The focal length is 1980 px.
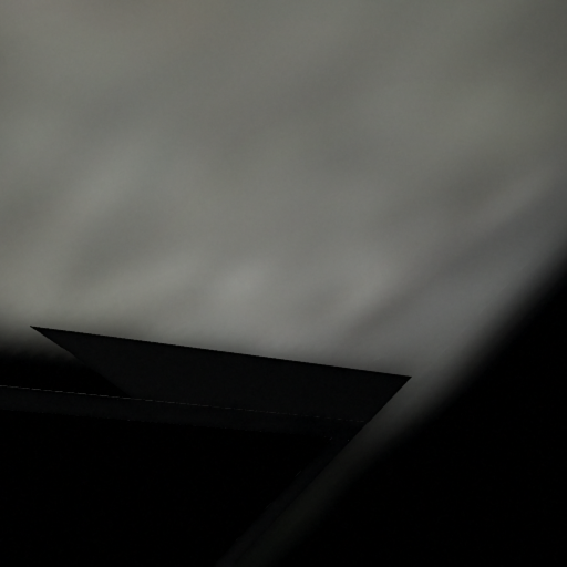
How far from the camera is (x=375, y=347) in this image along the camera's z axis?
2775 millimetres

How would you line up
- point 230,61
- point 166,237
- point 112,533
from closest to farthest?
1. point 230,61
2. point 166,237
3. point 112,533

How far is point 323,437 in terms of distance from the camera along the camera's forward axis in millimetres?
2901

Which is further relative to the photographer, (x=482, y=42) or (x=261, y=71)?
(x=482, y=42)

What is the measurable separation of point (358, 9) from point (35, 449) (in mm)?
715

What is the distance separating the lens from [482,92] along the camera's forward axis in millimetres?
2424

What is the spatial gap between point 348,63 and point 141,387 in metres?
0.54

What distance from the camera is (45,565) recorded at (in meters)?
2.72

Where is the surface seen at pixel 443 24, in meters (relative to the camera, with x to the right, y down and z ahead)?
(0.183, -0.296, 2.269)

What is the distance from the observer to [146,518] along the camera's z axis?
278.4cm

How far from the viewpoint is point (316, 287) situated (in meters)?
2.56

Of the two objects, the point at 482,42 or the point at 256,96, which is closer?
the point at 256,96

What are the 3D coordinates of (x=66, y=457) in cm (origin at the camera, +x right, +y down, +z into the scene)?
(-27.7, 22.3, 253.6)

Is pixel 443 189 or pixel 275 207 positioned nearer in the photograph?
pixel 275 207

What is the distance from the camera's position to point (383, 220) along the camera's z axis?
2.53m

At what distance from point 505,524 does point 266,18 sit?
67.11 inches

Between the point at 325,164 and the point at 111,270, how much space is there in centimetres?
28.8

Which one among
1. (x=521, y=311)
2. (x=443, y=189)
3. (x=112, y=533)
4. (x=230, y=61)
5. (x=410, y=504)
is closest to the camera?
(x=230, y=61)

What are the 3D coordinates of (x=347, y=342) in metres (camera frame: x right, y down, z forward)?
(0.087, 0.081, 2.719)

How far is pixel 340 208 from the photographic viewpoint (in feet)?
8.03

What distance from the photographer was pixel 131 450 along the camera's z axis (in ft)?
8.57

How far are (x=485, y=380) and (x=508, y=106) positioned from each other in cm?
68.5

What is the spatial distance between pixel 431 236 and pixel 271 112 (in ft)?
1.57
